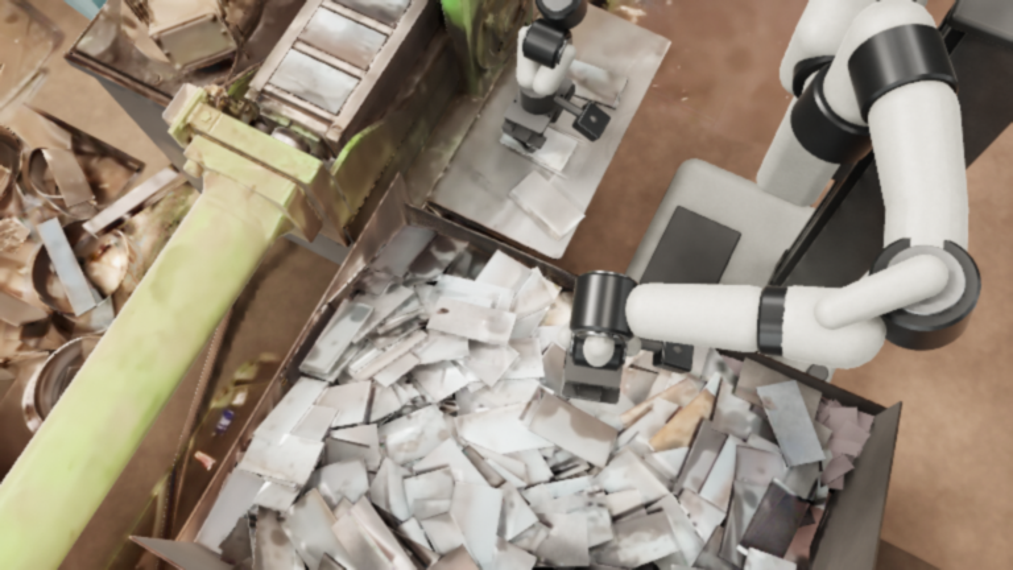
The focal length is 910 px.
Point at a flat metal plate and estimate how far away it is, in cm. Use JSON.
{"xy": [744, 414], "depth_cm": 124.3}
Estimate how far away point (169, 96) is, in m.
1.571
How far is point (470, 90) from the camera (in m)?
1.502
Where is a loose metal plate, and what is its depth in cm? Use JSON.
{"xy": [558, 424], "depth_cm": 123.3}
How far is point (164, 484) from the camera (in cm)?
203.2
